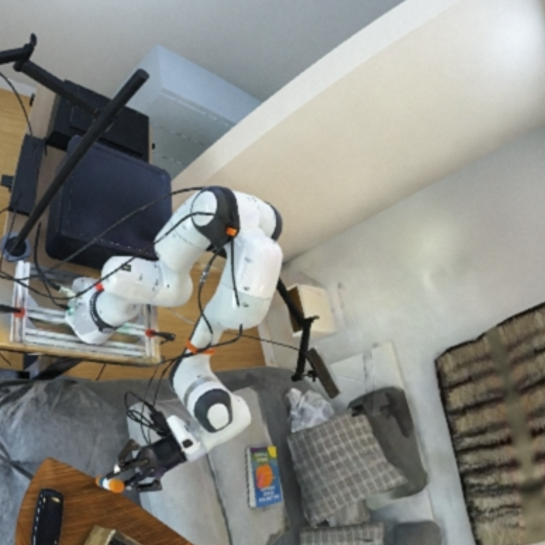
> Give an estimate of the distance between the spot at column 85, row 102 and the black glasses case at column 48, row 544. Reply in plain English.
Straight-line distance, the spot at column 85, row 102 to the black glasses case at column 48, row 544: 0.95 m.
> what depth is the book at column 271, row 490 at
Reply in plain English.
Seen from the camera, the book at column 271, row 490 lies at a depth of 1.50 m.
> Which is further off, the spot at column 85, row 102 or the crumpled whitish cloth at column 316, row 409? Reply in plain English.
Between the spot at column 85, row 102 and the crumpled whitish cloth at column 316, row 409, the one lying at greater depth is the crumpled whitish cloth at column 316, row 409.
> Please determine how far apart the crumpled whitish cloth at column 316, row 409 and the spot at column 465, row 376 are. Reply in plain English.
The direct distance between the crumpled whitish cloth at column 316, row 409 and the spot at column 465, row 376 works out to 0.86 m.
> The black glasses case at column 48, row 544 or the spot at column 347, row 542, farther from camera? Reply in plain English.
Of the black glasses case at column 48, row 544 and the spot at column 347, row 542, the more distant from the viewpoint is the spot at column 347, row 542.
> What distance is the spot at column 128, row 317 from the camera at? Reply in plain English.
Measured from the camera, the spot at column 128, row 317 is 1.07 m away.
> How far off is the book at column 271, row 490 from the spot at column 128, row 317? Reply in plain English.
Between the spot at column 128, row 317 and the book at column 271, row 490, the distance is 0.94 m.
